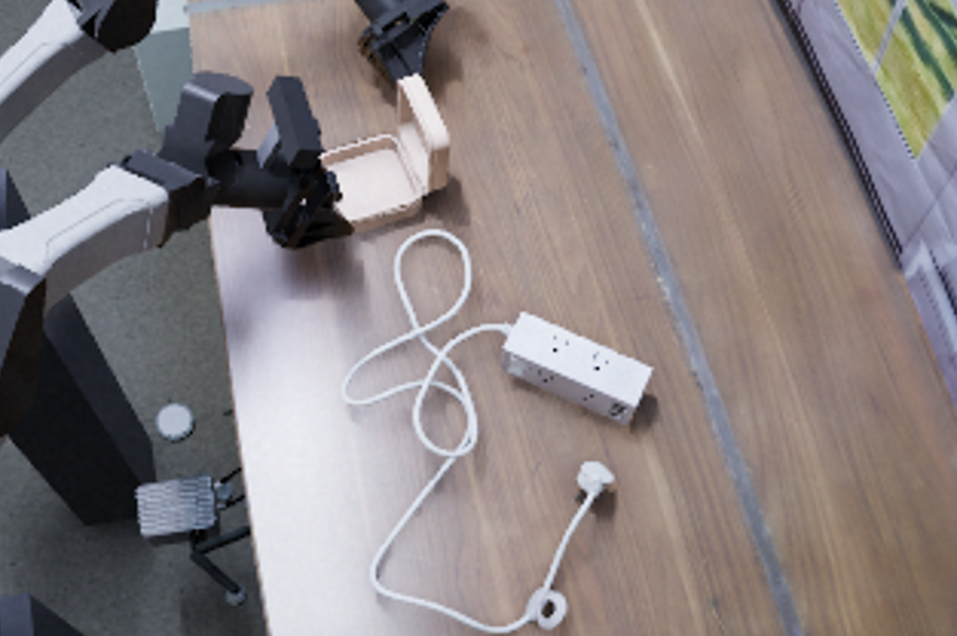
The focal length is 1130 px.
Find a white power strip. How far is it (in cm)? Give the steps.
Position in the image: (557, 350)
Edges: (507, 339), (640, 397)
Span in the image = sqrt((640 - 507)^2 + (397 - 339)^2) = 145 px
Physical span ≈ 14.0 cm
Distance from the camera = focal length * physical span / span in the image = 1130 * 14.0 / 145 = 109.1 cm
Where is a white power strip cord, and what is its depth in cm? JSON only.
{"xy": [591, 472], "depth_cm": 104.2}
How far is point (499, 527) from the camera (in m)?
1.050
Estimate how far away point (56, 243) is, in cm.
80.3
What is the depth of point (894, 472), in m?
1.097
